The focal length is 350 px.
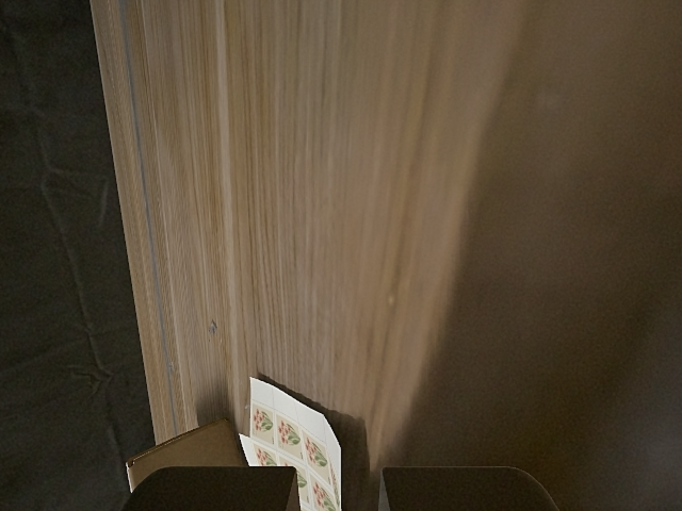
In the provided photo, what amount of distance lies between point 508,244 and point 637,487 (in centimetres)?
5.0

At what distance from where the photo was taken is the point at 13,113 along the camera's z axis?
0.524 metres

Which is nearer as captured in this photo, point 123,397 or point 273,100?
point 273,100

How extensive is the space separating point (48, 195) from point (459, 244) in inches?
27.96

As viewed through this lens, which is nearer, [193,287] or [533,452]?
[533,452]

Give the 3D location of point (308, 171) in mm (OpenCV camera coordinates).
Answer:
(-12, -32, 133)

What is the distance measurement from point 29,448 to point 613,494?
0.945 metres

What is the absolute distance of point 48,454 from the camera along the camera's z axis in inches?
27.51

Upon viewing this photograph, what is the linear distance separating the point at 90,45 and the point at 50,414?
2.193 feet

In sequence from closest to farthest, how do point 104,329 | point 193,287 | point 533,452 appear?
point 533,452 → point 193,287 → point 104,329

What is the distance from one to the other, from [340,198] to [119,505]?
1081 millimetres

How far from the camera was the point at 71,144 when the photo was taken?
1.873ft

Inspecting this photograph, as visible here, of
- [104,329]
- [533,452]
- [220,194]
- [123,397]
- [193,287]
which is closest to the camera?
[533,452]

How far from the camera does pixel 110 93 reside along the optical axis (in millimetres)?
497

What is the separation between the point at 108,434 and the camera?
0.773m

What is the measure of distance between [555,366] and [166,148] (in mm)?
317

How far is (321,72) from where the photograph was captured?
0.118 m

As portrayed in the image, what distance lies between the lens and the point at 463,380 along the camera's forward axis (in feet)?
0.301

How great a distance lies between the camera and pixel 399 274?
10.4 centimetres

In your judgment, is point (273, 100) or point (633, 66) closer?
point (633, 66)

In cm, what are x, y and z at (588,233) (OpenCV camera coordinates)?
(4.6, -0.4, 6.4)

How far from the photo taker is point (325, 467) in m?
0.153

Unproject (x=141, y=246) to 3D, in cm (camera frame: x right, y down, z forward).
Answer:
(-28.6, -1.3, 49.7)
